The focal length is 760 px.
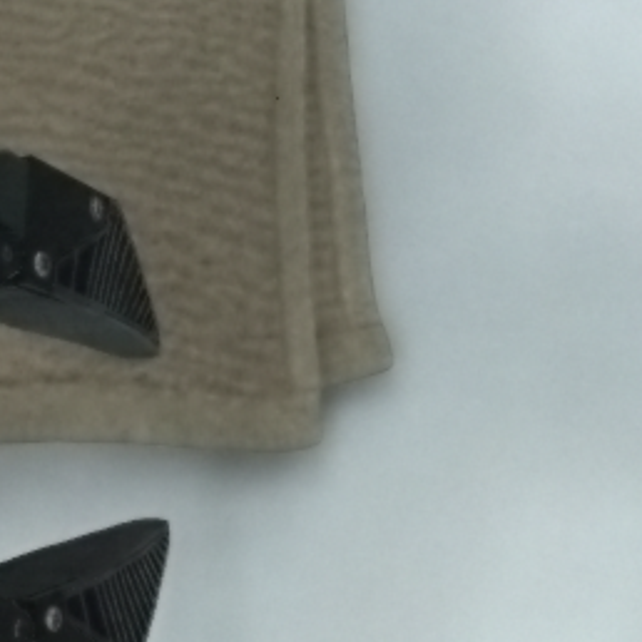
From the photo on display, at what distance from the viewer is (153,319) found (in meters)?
0.196

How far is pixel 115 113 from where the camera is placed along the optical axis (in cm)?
24.9

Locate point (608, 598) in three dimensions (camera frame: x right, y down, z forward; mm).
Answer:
(114, 111, 274)

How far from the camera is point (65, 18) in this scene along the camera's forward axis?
0.818ft

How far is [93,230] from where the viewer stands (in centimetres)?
15.6

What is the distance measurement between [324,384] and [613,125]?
17.5 centimetres

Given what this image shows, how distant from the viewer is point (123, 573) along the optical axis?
15.9 centimetres

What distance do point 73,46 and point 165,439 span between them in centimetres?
14.0

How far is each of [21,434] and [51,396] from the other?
0.014m

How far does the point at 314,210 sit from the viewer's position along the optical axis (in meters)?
0.264

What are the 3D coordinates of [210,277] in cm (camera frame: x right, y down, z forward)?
(-3.6, -1.4, 24.5)

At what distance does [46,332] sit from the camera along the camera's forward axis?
17.4 centimetres

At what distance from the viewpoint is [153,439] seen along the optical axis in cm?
22.7

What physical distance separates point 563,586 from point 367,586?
8.1 centimetres

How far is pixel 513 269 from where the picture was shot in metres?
0.286

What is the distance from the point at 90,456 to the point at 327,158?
0.429 ft

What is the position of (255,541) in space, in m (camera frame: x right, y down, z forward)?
(-0.024, 0.073, 0.248)
